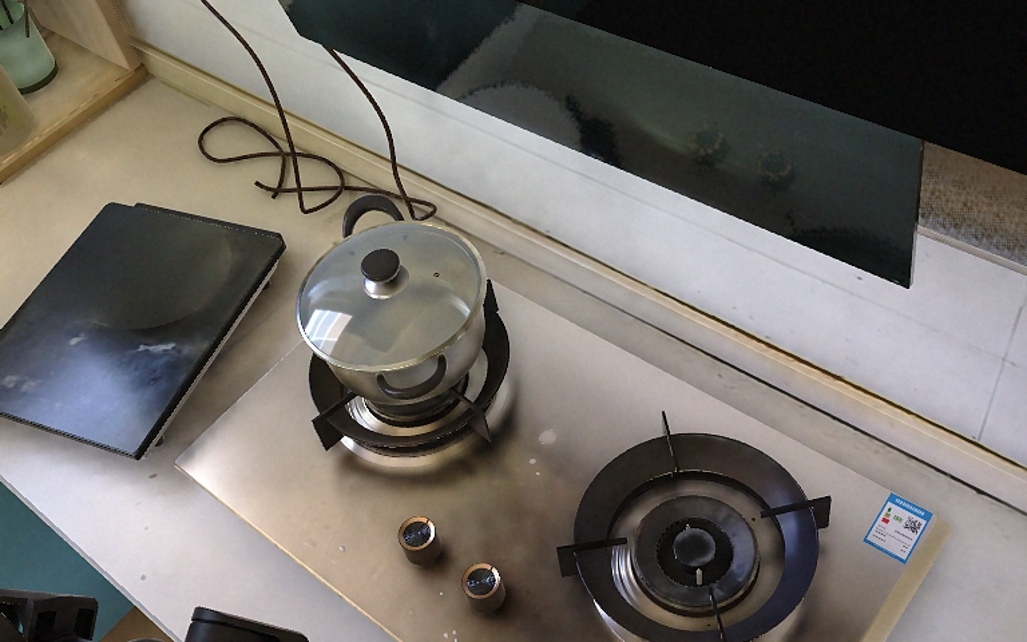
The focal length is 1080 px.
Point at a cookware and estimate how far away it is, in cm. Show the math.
Position in the image: (373, 285)
Endpoints: (303, 340), (478, 253)
Size in the image = √((478 − 303)² + (340 − 253)²) = 195 px
Physical size ≈ 21.4 cm
Depth = focal length × physical size ÷ size in the image = 1080 × 21.4 ÷ 195 = 118.5 cm
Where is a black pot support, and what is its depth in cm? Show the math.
Position in the image: (765, 478)
Endpoints: (588, 486), (803, 597)
Size in the image = √((803 − 588)² + (597 − 486)²) = 242 px
Physical size ≈ 24.1 cm
Depth = focal length × physical size ÷ size in the image = 1080 × 24.1 ÷ 242 = 107.6 cm
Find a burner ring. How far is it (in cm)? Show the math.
Position in the image: (713, 514)
Endpoints: (633, 551), (756, 551)
Size in the image = 756 − 633 = 123 px
Physical size ≈ 12.3 cm
Depth = focal length × physical size ÷ size in the image = 1080 × 12.3 ÷ 123 = 108.0 cm
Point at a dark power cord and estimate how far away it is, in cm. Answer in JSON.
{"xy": [408, 203], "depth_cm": 136.6}
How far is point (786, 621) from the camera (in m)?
1.069
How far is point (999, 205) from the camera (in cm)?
69.0
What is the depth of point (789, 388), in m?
1.241
